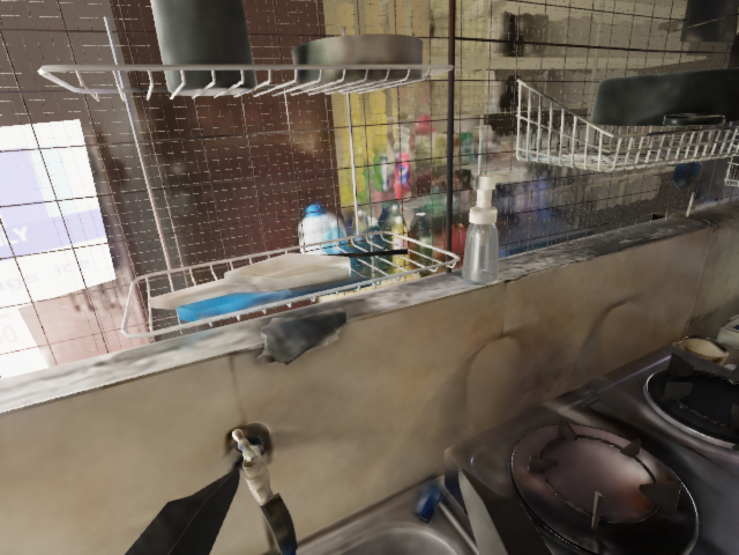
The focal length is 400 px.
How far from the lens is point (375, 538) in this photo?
25.09 inches

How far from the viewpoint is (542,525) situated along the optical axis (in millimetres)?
506

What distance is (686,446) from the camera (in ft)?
2.018

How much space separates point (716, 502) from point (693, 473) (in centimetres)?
4.7

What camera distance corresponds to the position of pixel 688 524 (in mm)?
490

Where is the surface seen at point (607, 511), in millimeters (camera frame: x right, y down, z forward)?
(311, 305, 521)

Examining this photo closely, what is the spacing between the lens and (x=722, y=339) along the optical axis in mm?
972

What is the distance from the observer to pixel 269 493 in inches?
17.49

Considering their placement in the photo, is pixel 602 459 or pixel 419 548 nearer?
pixel 602 459

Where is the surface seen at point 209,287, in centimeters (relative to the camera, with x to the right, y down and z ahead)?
(-17.5, 1.1, 43.7)

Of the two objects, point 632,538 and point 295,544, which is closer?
point 295,544

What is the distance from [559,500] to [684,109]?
0.572 m

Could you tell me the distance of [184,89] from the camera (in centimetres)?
39.1

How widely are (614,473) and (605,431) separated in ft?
0.256

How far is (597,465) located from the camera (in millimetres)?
589

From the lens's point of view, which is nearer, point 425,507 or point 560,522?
point 560,522

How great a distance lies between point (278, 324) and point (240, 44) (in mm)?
309
